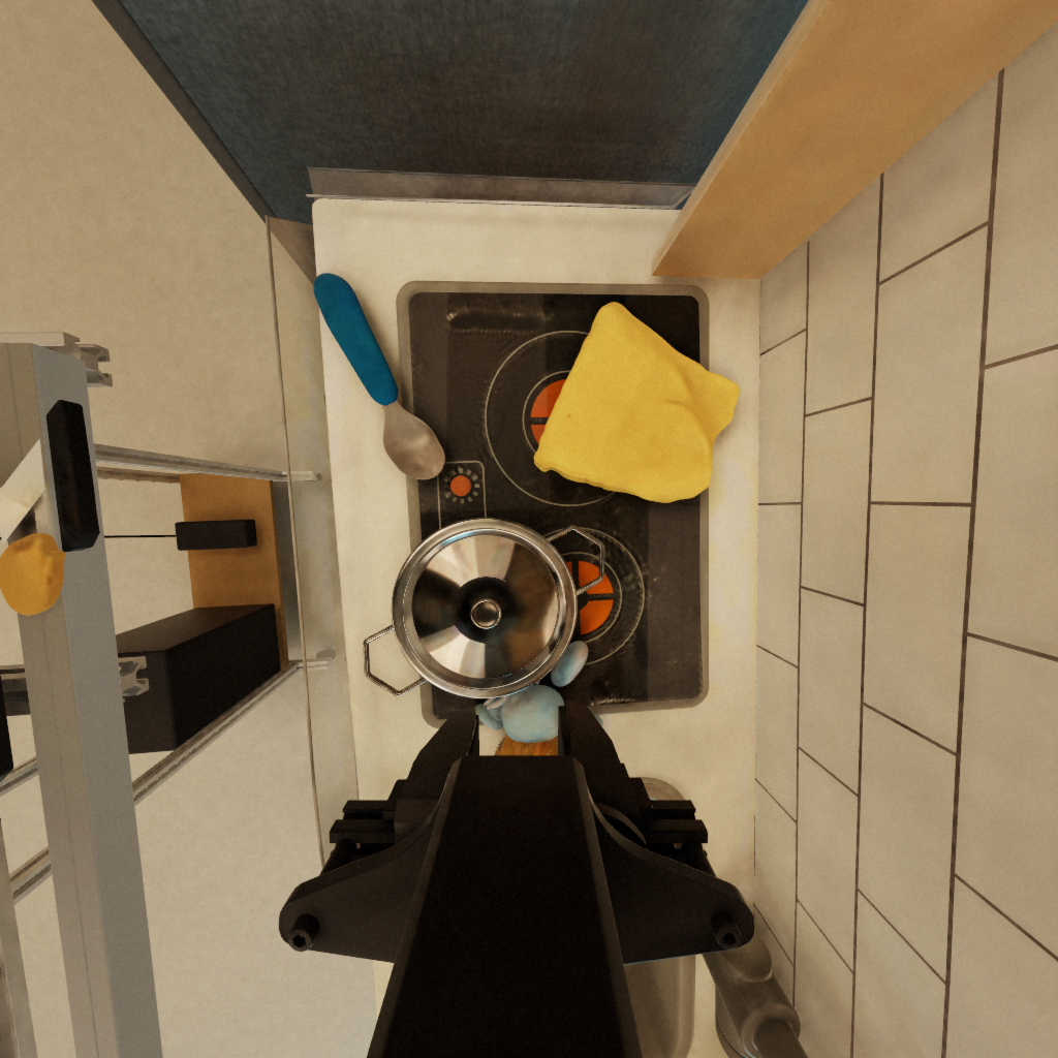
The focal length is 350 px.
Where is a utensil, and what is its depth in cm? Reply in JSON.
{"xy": [401, 435], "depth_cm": 21.1}
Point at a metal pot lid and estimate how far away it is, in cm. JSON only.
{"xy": [498, 589], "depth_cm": 19.5}
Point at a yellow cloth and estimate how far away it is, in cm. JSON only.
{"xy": [629, 429], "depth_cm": 20.9}
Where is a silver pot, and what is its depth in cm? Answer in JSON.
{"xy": [404, 580], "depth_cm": 19.0}
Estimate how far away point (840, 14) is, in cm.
10.5
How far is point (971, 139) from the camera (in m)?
0.127
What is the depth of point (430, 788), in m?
0.095
